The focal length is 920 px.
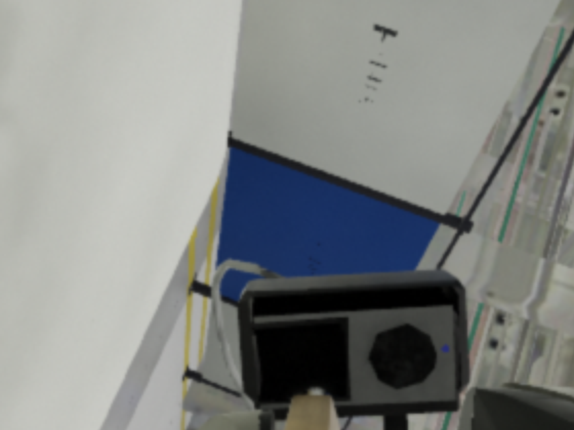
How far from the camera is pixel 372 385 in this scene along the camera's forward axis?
0.866 ft

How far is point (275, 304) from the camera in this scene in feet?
0.915

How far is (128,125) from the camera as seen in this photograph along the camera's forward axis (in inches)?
19.50

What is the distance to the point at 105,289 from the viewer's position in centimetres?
57.5

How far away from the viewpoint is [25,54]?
1.093 ft

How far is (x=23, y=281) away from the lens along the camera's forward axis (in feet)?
1.365

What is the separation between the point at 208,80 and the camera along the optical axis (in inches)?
25.69

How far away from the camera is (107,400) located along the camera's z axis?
0.708m

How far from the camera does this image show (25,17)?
32.3 centimetres
